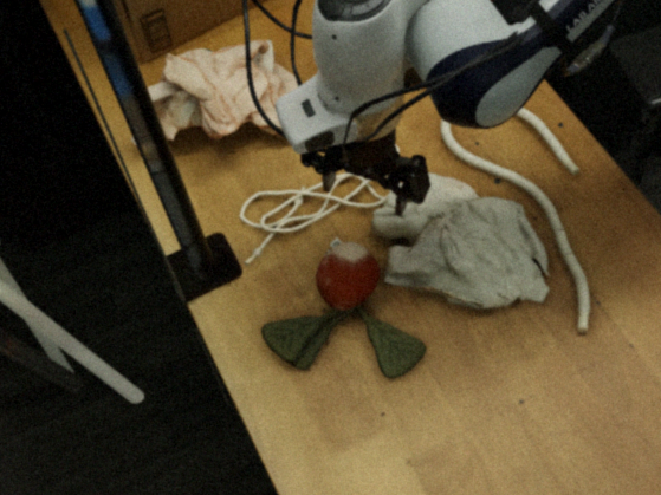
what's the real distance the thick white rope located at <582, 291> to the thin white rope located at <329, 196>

It's about 0.35 m.

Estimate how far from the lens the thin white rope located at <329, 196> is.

Roughly 1.34 m.

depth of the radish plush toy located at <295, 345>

Looks like 1.21 m.

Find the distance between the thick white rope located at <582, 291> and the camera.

I'd estimate 1.22 m.

